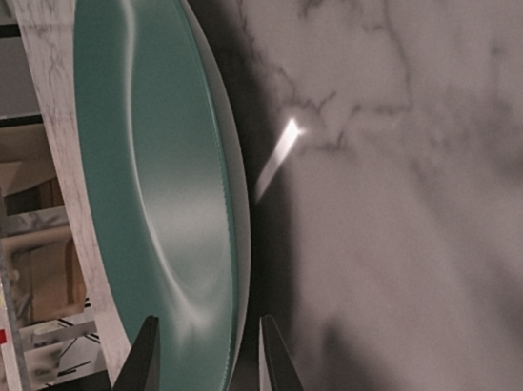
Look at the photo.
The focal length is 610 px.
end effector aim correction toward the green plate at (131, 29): 0.03 meters left, then 0.05 meters up
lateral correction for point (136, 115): 0.03 meters left
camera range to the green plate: 0.25 meters
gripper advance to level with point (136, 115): 0.14 meters
